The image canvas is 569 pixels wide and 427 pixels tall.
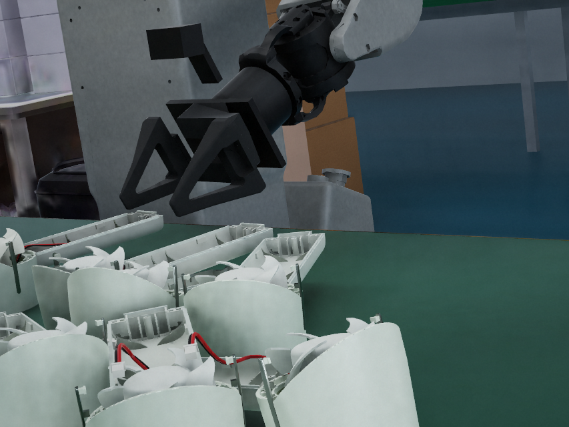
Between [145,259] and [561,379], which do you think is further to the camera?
[145,259]

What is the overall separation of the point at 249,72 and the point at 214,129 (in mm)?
92

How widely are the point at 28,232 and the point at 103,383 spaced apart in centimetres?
57.1

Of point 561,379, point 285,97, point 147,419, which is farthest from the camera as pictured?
point 285,97

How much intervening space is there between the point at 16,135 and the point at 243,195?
5.790 feet

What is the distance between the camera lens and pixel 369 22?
1.045 m

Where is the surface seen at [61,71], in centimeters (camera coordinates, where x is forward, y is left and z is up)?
(269.4, 50.9, 32.4)

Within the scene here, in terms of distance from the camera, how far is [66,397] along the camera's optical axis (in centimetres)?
53.8

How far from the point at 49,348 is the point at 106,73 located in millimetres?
818

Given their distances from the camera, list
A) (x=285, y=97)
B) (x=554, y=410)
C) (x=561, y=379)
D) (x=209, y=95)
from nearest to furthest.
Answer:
1. (x=554, y=410)
2. (x=561, y=379)
3. (x=285, y=97)
4. (x=209, y=95)

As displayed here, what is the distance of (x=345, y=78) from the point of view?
1.032 metres

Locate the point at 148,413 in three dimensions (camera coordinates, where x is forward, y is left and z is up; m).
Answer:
(0.451, 0.052, -0.076)

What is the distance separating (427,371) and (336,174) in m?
1.020

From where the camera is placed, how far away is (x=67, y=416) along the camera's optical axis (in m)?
0.540

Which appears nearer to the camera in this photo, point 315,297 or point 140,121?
point 315,297

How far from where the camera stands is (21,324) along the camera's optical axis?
696 mm

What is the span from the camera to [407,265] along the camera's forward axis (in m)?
0.799

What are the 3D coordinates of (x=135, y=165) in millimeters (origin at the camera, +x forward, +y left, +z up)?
(955, 120, 39)

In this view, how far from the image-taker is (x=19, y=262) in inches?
32.32

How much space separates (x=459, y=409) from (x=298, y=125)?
2320mm

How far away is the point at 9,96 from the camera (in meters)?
2.783

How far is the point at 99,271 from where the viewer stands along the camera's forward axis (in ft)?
2.081

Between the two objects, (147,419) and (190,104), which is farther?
(190,104)
